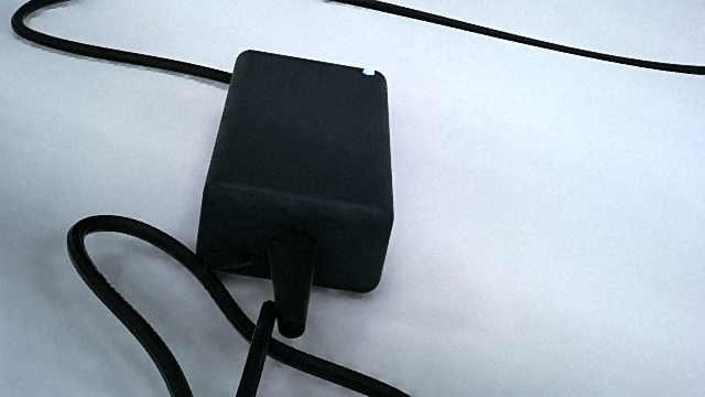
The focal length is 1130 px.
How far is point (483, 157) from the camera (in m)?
0.392
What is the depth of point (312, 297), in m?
0.300
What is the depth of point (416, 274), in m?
0.319
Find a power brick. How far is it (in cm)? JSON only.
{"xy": [283, 129], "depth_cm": 31.9}
